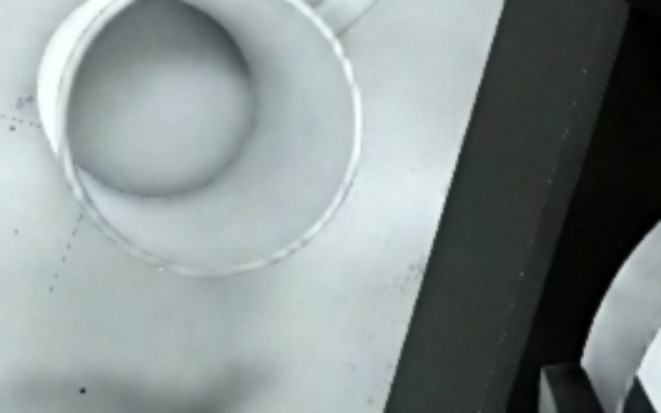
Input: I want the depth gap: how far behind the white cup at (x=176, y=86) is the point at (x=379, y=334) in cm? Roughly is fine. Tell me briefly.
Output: 5 centimetres.
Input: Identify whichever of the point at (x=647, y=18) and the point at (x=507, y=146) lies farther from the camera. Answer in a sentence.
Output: The more distant is the point at (x=507, y=146).
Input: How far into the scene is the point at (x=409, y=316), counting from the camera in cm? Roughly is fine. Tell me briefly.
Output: Around 33 centimetres.
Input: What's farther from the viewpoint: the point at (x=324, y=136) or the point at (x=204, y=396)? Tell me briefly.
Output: Farther: the point at (x=204, y=396)
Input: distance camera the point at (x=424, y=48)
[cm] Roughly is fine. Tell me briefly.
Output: Somewhere near 32 centimetres.
